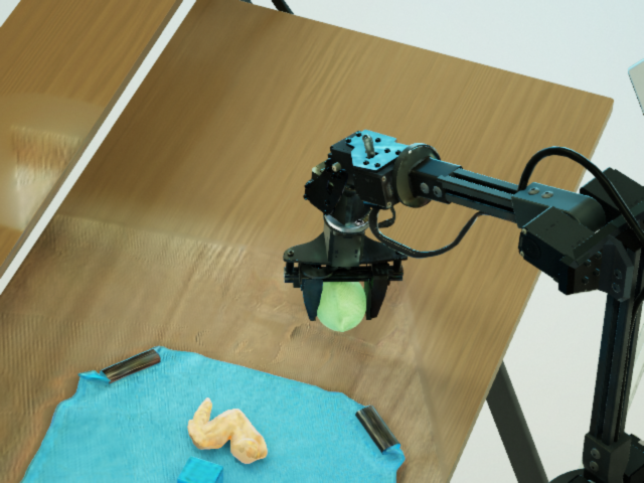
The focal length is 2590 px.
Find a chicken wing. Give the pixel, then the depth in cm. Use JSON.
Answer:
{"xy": [248, 436], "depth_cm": 211.2}

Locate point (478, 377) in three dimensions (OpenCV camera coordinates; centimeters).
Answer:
(13.3, 11.6, 219.8)

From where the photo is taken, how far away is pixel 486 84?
2487 millimetres

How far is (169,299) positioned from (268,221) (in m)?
0.134

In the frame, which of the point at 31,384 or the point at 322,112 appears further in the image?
the point at 322,112

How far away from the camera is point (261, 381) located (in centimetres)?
217.9

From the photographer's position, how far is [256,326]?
2.231 metres

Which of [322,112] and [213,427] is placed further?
[322,112]

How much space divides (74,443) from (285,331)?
0.724 feet

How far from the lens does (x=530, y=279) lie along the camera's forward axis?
2.290 m

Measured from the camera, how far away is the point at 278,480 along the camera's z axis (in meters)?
2.099

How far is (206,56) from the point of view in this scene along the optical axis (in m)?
2.498

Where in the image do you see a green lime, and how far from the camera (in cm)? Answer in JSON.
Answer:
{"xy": [347, 313], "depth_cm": 213.9}

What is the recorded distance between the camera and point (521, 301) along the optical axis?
7.443 feet

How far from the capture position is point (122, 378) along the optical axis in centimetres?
217.4

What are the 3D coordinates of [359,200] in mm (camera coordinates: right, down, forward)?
(30, -33, 2078)

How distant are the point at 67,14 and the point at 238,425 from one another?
444 mm

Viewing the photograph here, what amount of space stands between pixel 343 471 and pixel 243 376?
134 mm

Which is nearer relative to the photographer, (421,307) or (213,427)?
(213,427)
